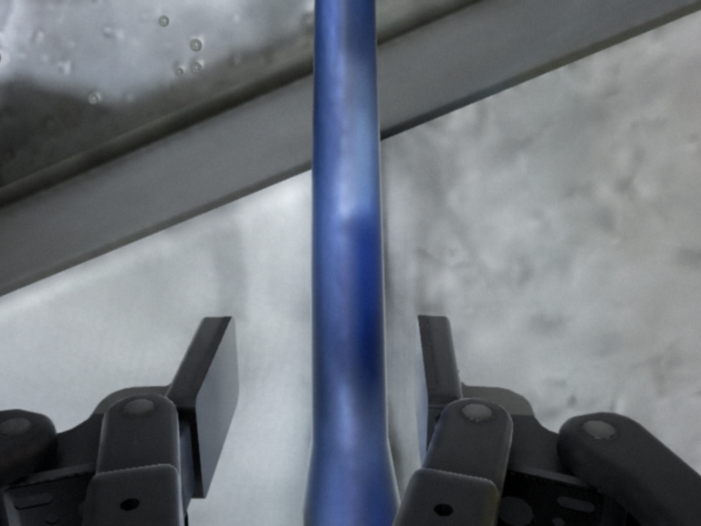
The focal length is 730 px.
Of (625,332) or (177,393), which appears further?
(625,332)

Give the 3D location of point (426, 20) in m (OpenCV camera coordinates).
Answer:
(0.043, -0.136, 0.411)

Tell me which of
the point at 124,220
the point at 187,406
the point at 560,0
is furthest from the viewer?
the point at 560,0

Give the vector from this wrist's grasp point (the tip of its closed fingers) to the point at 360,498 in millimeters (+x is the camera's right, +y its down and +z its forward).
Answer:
(8, 35, 4)

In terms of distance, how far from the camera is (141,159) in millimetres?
370

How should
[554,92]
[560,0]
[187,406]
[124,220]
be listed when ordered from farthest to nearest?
1. [560,0]
2. [124,220]
3. [554,92]
4. [187,406]

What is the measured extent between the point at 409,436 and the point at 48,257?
0.106 metres

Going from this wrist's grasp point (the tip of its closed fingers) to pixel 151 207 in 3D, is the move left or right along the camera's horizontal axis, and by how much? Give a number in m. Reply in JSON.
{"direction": "left", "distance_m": 0.049}

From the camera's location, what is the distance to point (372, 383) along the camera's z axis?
168 millimetres

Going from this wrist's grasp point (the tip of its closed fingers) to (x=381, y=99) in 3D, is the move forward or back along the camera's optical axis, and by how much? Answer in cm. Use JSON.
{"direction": "forward", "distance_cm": 4.4}

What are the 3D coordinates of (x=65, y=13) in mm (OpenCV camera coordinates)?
(-171, -149, 441)

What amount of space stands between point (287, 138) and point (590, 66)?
0.093 metres

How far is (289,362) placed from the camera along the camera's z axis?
0.612ft

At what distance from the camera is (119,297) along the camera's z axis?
0.182 metres

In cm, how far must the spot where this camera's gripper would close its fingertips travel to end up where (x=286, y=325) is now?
1.8

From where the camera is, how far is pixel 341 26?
0.144 meters

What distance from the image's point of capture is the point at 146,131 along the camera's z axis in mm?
444

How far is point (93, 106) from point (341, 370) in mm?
348

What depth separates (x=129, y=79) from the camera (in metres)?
0.446

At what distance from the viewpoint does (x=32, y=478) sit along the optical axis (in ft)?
0.374

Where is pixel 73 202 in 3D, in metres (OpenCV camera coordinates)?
(-0.116, -0.026, 0.310)

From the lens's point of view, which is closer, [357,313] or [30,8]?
[357,313]

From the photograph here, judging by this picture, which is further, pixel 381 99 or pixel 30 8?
pixel 30 8

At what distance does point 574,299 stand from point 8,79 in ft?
1.316

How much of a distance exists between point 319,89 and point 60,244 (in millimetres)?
102

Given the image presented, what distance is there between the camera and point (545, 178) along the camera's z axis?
0.167 m

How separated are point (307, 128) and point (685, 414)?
0.131m
